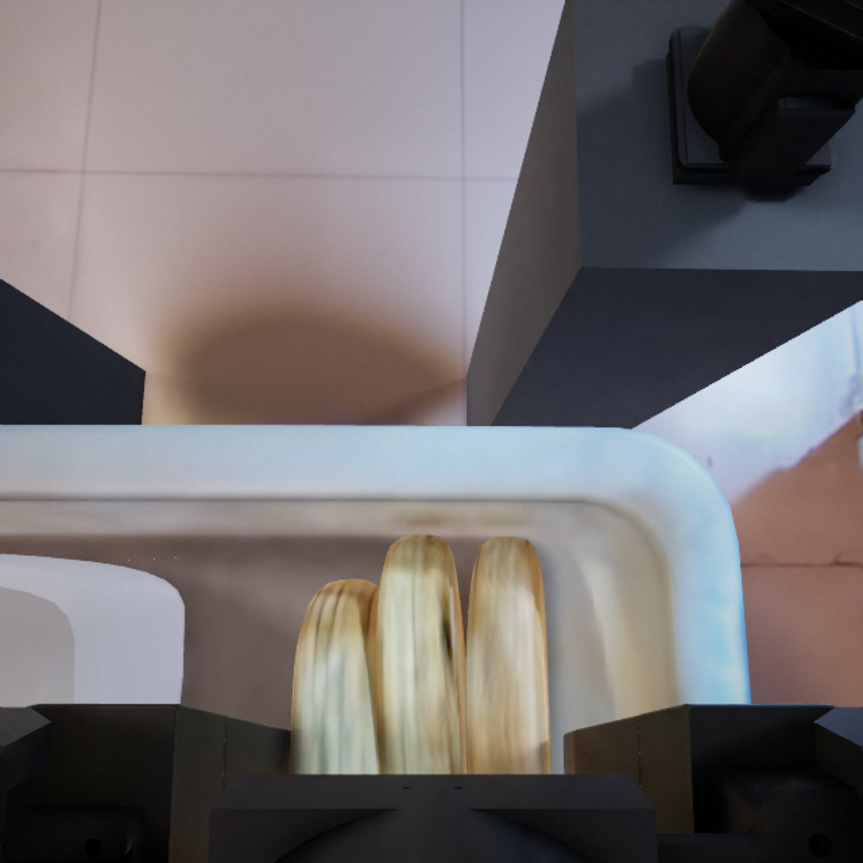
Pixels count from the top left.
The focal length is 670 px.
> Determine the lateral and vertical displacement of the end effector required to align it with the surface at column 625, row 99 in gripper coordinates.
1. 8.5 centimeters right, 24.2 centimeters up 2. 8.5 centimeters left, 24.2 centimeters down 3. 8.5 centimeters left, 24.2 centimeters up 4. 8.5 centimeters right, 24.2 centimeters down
1. 8.5 centimeters right, 24.2 centimeters up
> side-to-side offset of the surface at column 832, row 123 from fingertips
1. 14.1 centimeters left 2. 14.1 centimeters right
2. 14.1 centimeters right
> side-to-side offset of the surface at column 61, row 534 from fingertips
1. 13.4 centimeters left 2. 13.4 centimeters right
1. 13.4 centimeters left
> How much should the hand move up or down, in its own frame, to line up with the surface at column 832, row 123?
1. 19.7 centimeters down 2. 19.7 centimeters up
2. 19.7 centimeters up
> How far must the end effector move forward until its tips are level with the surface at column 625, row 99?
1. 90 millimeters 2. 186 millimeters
1. 90 millimeters
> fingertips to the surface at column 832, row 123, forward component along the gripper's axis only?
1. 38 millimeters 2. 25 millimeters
1. 38 millimeters
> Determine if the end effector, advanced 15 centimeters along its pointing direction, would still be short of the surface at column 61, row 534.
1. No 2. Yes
1. No
